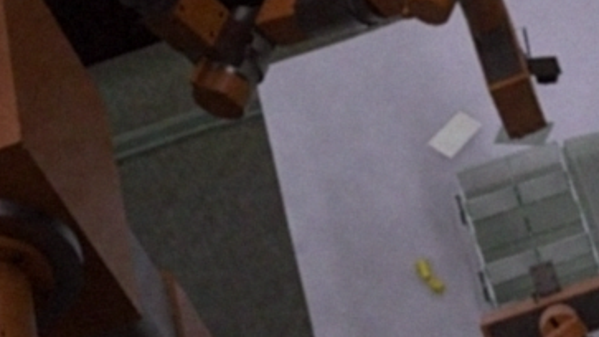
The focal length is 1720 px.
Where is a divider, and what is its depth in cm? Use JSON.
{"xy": [515, 265], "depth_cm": 197.8}
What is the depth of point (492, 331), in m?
1.77
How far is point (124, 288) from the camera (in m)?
1.47
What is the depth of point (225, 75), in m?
1.86
